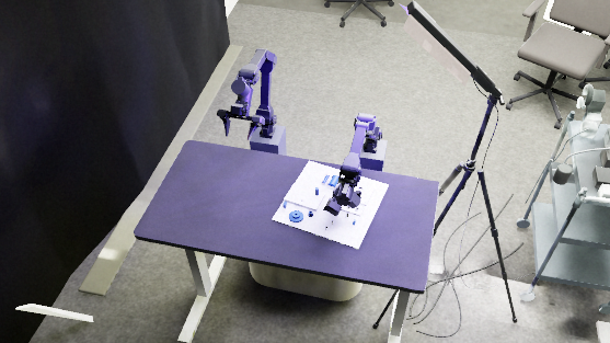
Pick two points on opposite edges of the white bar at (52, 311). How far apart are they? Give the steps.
Actual span: about 37.9 cm
Opposite edges: (20, 306), (92, 318)
Span in the image = sqrt((92 - 20)^2 + (318 - 306)^2) = 73 px
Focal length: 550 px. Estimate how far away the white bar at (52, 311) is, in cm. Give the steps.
Depth = focal length * actual span / span in the image = 550 * 37.9 / 73 = 285.5 cm
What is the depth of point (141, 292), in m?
3.074
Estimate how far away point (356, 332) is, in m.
2.925
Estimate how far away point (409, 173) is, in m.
3.700
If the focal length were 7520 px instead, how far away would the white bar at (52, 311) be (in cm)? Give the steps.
Depth = focal length * actual span / span in the image = 7520 * 37.9 / 73 = 3904.2 cm
